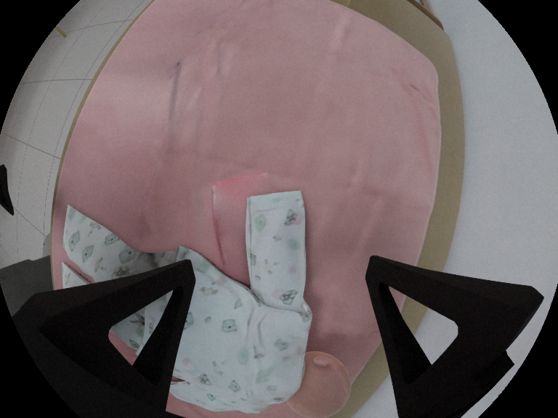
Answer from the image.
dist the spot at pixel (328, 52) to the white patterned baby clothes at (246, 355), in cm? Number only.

44

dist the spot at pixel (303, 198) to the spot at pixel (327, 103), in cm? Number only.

14

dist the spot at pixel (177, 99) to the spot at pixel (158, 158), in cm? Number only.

9

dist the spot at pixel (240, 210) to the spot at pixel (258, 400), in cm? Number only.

26

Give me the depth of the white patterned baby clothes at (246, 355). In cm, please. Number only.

18

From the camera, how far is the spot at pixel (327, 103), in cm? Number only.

26

